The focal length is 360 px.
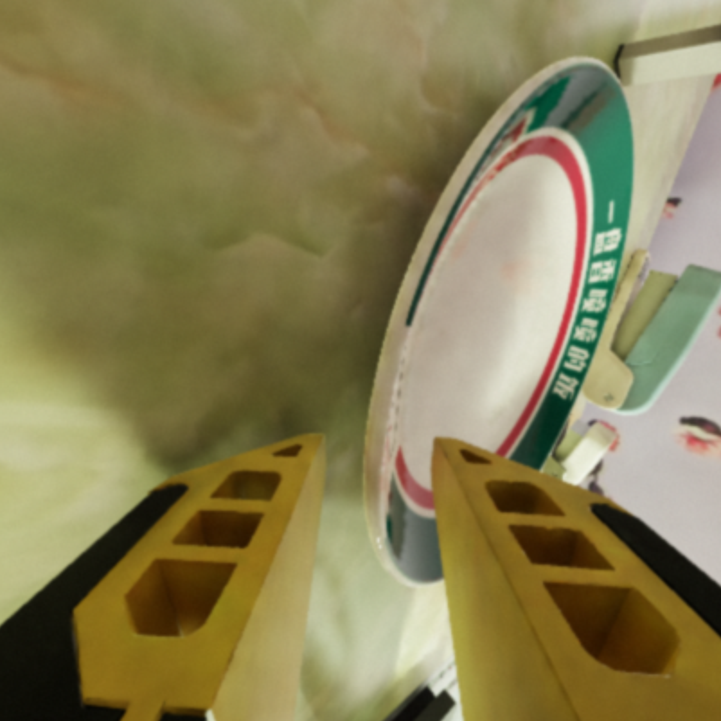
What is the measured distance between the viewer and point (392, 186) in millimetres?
91

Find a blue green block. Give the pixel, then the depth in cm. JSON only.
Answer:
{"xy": [660, 346], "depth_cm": 31.6}

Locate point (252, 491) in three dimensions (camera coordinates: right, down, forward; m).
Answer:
(-0.022, 0.024, 0.078)

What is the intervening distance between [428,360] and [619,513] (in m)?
0.069

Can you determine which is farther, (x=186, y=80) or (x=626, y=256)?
(x=626, y=256)

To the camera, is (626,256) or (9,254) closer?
(9,254)

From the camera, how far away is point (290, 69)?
0.060 m

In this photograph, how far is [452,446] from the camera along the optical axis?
8.7 centimetres

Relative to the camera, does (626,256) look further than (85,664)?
Yes

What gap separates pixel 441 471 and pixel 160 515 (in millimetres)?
56

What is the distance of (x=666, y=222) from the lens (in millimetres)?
426

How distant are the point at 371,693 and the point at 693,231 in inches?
21.27

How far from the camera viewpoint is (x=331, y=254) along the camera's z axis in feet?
0.283

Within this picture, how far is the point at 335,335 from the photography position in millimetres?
99

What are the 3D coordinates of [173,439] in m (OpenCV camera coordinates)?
(-0.039, 0.014, 0.078)

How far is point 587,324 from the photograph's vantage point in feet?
0.703

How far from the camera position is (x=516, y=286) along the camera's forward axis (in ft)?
0.512

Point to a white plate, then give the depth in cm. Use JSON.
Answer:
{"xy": [536, 284], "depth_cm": 17.2}

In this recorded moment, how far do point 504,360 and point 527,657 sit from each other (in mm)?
143
